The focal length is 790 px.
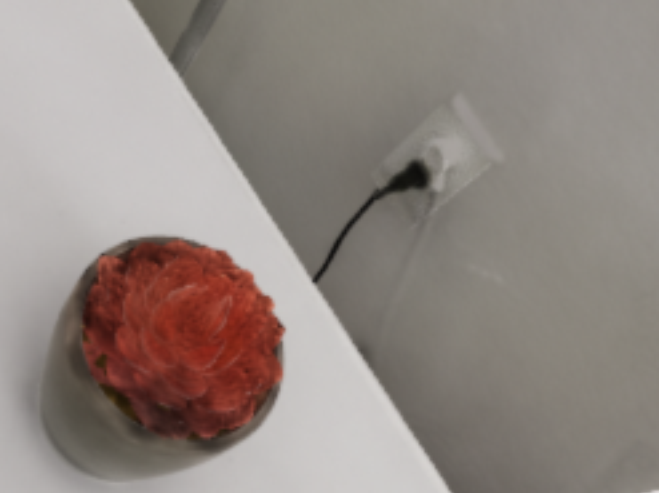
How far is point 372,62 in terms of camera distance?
0.74 meters

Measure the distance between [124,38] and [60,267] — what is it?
11.4 cm

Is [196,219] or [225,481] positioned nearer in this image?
[225,481]

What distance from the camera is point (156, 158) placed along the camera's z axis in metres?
0.30

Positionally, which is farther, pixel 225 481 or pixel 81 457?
pixel 225 481

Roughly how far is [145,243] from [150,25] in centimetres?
81.9

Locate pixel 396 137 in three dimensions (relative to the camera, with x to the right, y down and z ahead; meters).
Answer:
(0.062, -0.104, 0.753)

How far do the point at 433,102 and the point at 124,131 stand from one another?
1.509 ft

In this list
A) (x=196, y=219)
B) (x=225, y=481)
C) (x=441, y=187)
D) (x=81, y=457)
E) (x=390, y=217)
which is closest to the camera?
(x=81, y=457)

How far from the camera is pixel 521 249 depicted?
2.302 ft

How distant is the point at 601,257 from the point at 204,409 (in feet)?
1.72

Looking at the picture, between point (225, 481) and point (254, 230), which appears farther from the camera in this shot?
point (254, 230)

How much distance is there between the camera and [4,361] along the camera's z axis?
22.9 cm

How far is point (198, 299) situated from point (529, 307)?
0.56 metres

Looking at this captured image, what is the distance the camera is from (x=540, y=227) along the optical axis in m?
0.68

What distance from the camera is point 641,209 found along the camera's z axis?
0.62 m

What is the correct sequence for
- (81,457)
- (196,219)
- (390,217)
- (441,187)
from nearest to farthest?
(81,457), (196,219), (441,187), (390,217)

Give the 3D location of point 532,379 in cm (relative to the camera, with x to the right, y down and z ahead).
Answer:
(17.8, 11.8, 73.9)

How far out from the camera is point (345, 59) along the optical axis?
0.76 m

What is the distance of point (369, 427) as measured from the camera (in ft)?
0.95

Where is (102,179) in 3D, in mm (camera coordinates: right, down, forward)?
(-83, -24, 278)

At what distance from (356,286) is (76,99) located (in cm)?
58.7

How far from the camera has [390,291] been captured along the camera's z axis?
32.36 inches
